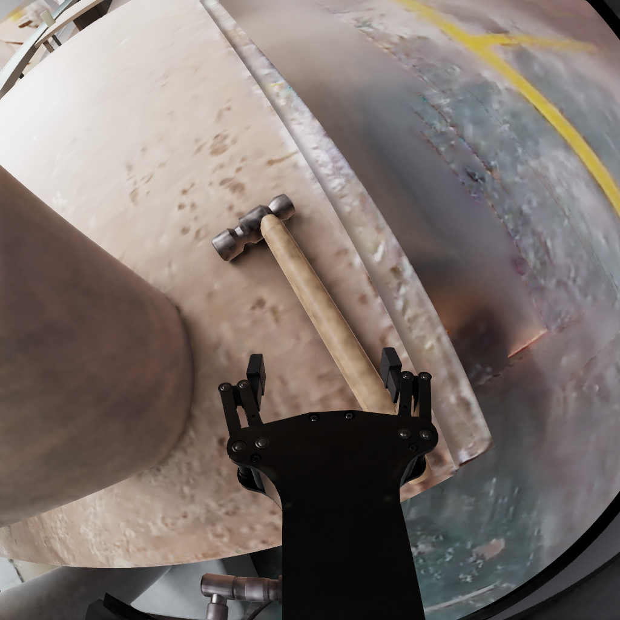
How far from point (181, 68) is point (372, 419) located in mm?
680

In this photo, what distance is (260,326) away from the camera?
29.7cm

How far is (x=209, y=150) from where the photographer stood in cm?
36.5

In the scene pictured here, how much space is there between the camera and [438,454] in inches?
9.79

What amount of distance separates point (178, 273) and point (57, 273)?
0.197 metres

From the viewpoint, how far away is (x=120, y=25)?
0.646m

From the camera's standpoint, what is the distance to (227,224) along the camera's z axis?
0.330m

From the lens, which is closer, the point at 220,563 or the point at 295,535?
the point at 295,535

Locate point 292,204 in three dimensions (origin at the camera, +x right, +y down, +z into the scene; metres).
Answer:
(-0.017, -0.107, 0.299)

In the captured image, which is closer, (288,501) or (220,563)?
(288,501)

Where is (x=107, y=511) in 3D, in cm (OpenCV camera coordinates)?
(-24.7, 24.5, 26.1)

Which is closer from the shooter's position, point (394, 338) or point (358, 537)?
point (358, 537)

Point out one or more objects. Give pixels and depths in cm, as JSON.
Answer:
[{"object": "hammer", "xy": [369, 392], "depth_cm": 24.3}]

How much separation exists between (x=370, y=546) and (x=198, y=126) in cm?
50.0

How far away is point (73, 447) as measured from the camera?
126 mm

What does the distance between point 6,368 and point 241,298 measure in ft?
0.765

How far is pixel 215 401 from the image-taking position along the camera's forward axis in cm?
28.3

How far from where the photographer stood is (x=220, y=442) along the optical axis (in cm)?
27.3
